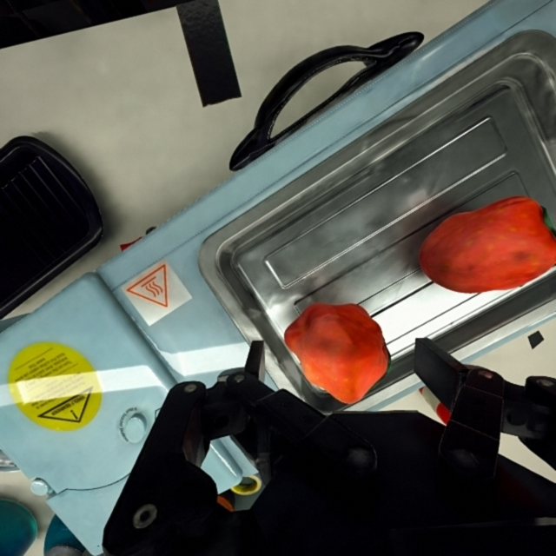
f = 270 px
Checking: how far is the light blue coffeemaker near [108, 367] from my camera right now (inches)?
Estimated at 6.9 in.
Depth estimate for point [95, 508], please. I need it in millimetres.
Point [95, 508] sits about 195 mm away.
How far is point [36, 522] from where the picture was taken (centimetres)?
About 45.9 cm.
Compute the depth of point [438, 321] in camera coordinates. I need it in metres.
About 0.178 m.
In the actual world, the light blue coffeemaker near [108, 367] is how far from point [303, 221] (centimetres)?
Just about 15.7 cm.
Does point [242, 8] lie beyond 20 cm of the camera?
Yes
